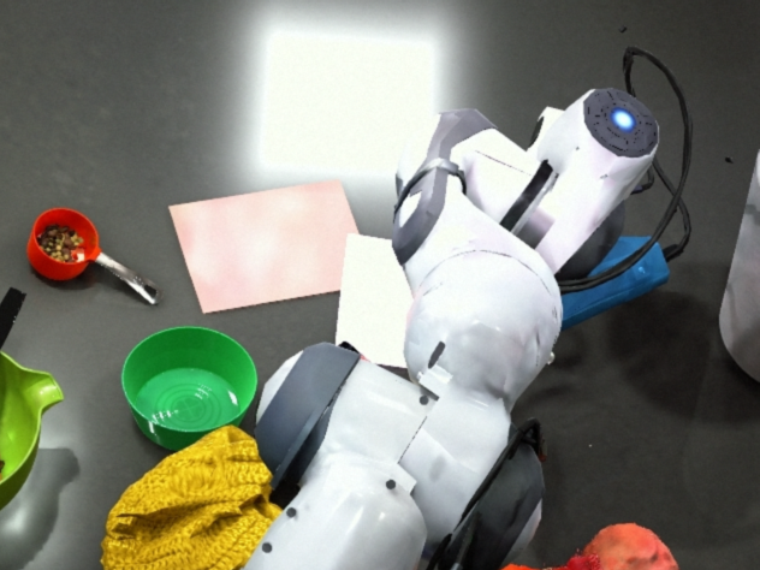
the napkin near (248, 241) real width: 0.17 meters
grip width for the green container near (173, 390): 0.12 meters
